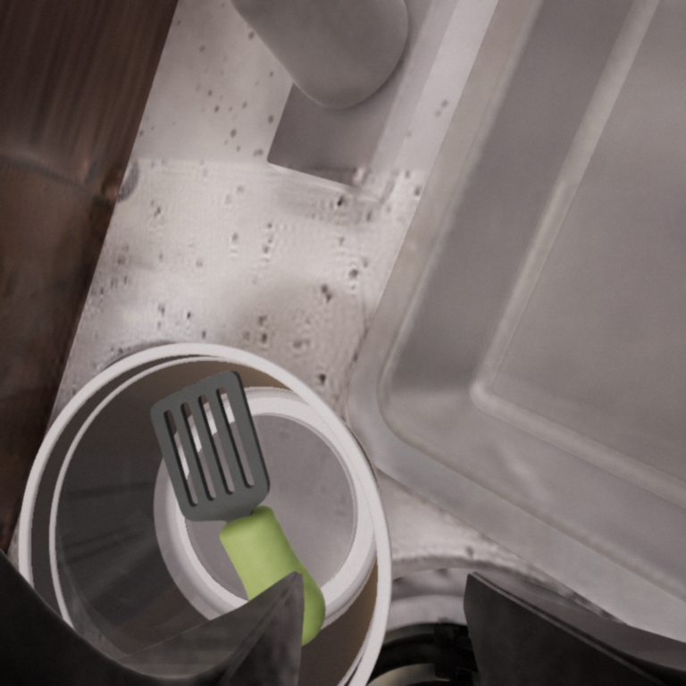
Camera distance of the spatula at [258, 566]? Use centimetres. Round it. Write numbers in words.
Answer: fifteen centimetres
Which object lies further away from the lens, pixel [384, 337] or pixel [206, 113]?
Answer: pixel [206, 113]
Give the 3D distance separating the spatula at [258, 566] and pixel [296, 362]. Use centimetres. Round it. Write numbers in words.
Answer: seven centimetres
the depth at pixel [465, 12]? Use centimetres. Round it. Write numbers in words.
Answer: seventeen centimetres
